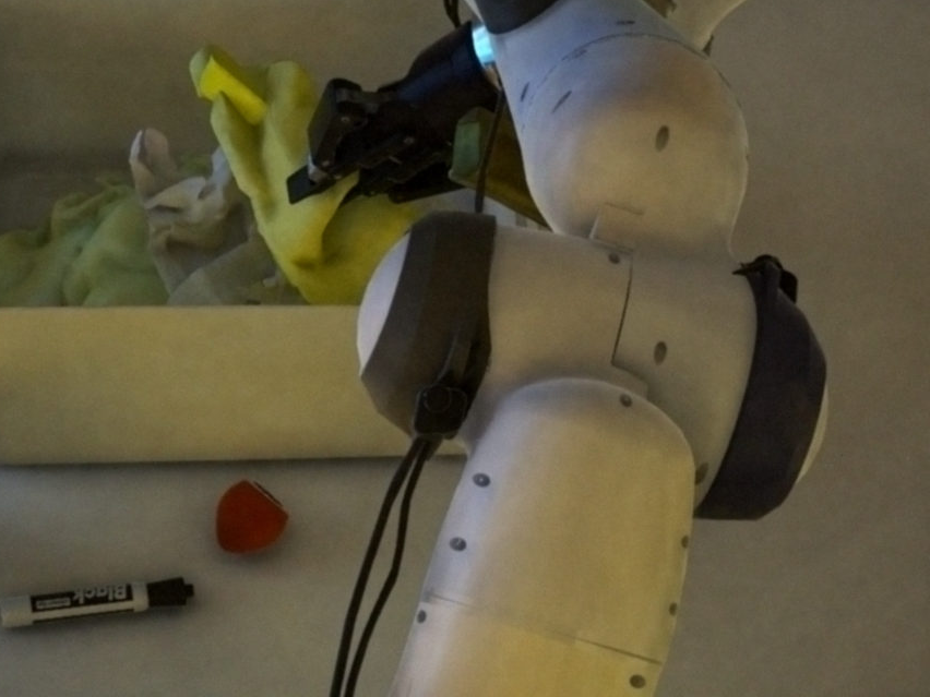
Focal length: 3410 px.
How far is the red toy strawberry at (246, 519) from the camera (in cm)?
214.9
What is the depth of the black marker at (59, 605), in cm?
211.1
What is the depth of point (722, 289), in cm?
155.8
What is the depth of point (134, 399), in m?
2.159
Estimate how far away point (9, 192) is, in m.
2.375
